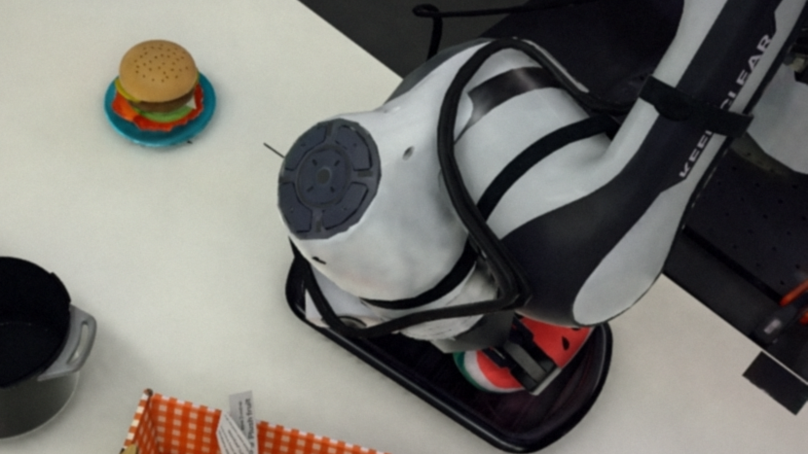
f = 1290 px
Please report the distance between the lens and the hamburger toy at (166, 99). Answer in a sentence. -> The depth of the hamburger toy at (166, 99) is 1.093m.
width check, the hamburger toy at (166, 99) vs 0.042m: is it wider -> yep
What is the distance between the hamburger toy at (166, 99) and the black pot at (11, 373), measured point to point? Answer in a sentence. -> The black pot at (11, 373) lies at a distance from the hamburger toy at (166, 99) of about 0.268m.
